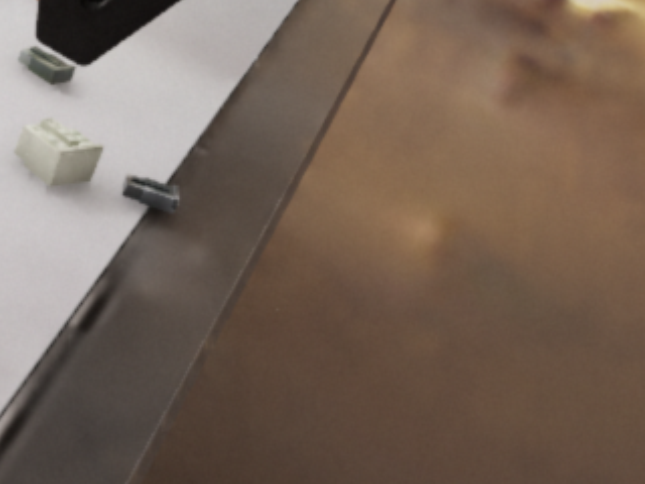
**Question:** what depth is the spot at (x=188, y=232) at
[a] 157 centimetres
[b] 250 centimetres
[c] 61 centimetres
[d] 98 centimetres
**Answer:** [c]

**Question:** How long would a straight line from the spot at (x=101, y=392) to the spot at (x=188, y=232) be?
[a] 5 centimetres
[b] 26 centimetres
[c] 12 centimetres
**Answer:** [c]

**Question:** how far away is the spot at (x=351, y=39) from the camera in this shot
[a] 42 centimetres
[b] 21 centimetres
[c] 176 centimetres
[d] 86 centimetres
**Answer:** [d]

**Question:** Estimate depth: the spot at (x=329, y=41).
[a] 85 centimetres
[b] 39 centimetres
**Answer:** [a]

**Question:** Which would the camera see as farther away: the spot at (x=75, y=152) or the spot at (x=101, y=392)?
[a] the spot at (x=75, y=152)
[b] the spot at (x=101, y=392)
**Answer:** [a]

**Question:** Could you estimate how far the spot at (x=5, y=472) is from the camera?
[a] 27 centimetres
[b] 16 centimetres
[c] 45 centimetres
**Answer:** [c]

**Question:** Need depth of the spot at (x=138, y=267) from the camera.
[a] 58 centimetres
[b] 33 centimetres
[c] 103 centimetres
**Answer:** [a]

